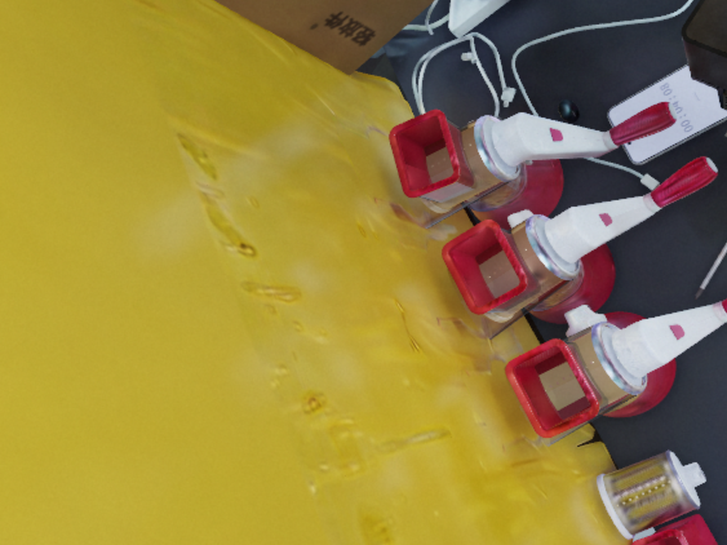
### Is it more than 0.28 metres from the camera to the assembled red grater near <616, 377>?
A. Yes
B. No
A

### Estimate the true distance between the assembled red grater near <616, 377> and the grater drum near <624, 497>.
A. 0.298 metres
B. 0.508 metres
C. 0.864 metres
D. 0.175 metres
D

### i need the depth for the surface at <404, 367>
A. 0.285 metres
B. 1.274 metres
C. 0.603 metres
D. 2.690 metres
C

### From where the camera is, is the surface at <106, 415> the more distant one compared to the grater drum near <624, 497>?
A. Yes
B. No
B

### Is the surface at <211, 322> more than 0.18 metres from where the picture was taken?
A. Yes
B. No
A

